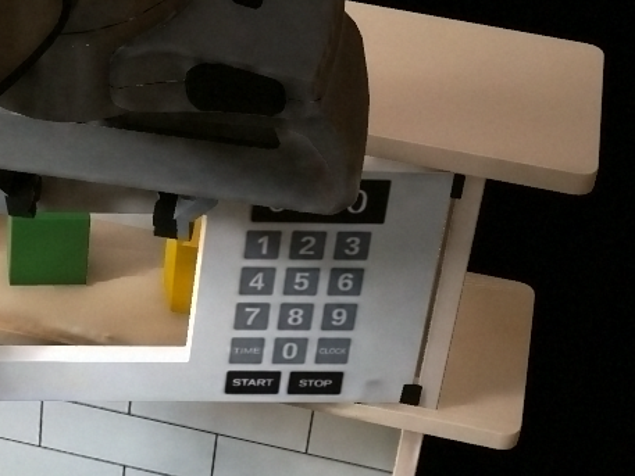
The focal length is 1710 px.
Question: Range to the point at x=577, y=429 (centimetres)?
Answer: 178.5

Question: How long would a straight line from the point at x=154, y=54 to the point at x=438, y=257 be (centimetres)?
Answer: 26.5

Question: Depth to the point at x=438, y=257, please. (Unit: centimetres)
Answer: 75.2

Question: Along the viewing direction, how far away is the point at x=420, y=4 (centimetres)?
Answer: 156.0

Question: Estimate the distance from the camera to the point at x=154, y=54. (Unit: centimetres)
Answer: 51.5

